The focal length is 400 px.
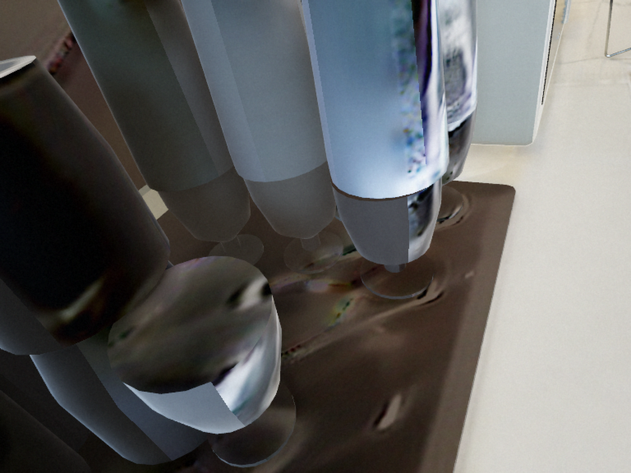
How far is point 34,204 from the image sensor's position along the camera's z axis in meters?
0.128

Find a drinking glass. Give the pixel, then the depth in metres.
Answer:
(410,229), 0.222 metres

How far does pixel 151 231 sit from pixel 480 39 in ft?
0.975

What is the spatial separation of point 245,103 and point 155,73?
5.1 centimetres

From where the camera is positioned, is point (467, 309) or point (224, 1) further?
point (467, 309)

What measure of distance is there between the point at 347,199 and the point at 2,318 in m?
0.157

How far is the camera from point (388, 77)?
0.571ft

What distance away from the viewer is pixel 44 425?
207mm

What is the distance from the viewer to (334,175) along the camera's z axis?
0.222 metres

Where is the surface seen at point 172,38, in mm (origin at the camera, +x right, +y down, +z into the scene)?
(-76, -106, 214)

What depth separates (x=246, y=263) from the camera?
0.567ft

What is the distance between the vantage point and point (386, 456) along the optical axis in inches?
7.48

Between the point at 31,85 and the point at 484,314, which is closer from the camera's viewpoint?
the point at 31,85

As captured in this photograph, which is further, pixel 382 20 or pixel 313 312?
pixel 313 312

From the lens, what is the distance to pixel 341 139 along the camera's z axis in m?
0.200

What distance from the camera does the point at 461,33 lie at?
0.751ft

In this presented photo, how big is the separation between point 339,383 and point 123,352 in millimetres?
120

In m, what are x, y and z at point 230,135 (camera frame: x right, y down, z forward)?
(-0.049, -0.058, 0.234)
